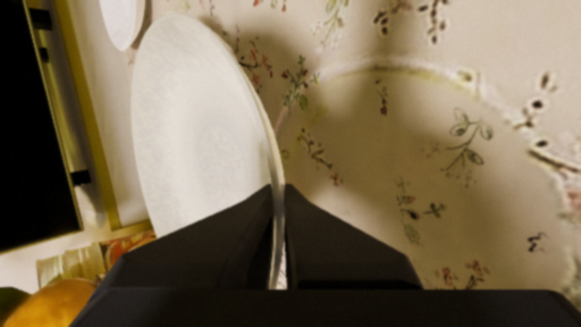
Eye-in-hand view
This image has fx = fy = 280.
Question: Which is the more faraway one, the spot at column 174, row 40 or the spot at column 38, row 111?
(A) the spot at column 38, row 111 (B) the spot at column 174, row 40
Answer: A

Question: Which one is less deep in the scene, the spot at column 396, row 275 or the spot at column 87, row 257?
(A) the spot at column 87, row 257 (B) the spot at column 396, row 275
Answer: B

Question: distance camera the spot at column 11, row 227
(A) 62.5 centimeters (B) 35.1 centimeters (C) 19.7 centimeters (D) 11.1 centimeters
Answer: B

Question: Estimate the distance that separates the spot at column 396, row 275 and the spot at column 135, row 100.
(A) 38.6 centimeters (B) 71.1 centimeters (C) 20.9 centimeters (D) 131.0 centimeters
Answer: C

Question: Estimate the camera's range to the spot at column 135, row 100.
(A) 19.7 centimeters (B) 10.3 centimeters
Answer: A

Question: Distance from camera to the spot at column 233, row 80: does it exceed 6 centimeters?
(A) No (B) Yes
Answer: B

